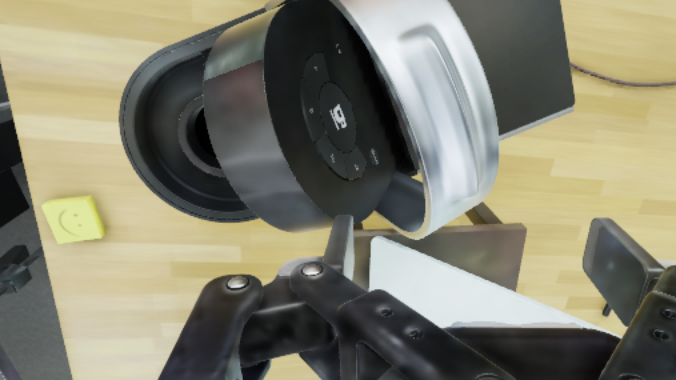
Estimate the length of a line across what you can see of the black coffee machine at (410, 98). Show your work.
Physical size ≈ 27.4 cm
Edge pixels: (121, 98), (574, 98)
Size in the image = 574 − 121 = 453 px
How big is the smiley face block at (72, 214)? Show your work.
Physical size ≈ 5.6 cm
Edge pixels: (70, 197), (77, 241)
Size in the image = √((77 − 70)² + (241 − 197)²) = 45 px
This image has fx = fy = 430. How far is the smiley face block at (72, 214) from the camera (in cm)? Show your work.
Distance from the camera = focal length × physical size / size in the image = 430 × 5.6 / 45 = 53.5 cm
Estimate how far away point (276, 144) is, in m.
0.169
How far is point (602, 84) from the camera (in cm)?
59.3
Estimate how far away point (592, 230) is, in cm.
15.5
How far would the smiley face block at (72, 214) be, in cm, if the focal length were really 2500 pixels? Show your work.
Distance from the camera = focal length × physical size / size in the image = 2500 × 5.6 / 45 = 311.1 cm
